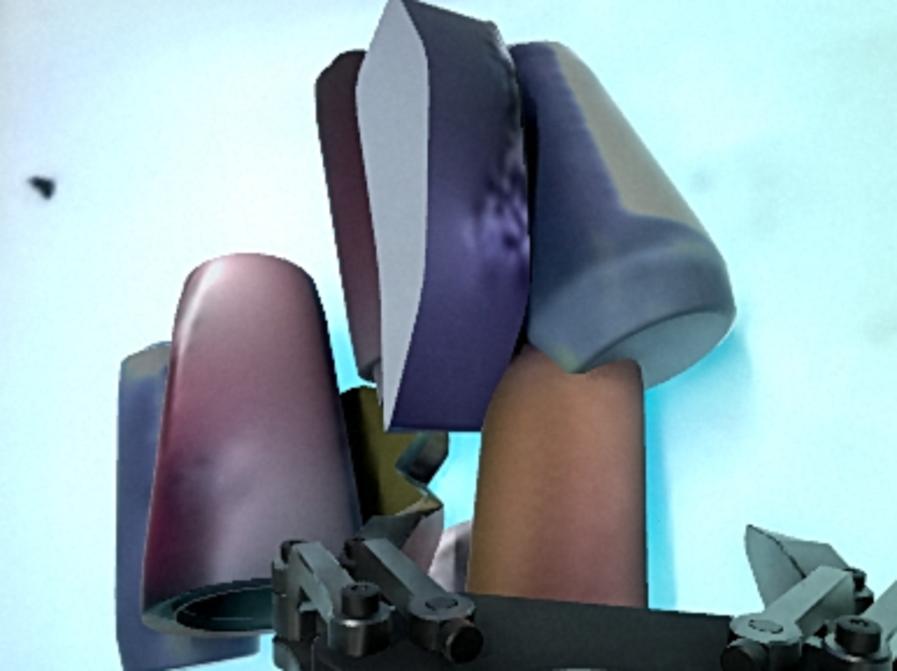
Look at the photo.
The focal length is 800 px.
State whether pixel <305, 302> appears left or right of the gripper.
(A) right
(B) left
B
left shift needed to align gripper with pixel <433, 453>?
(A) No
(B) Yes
B
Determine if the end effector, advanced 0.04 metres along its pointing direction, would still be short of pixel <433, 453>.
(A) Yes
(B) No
B
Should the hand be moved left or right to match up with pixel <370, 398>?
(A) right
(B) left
B
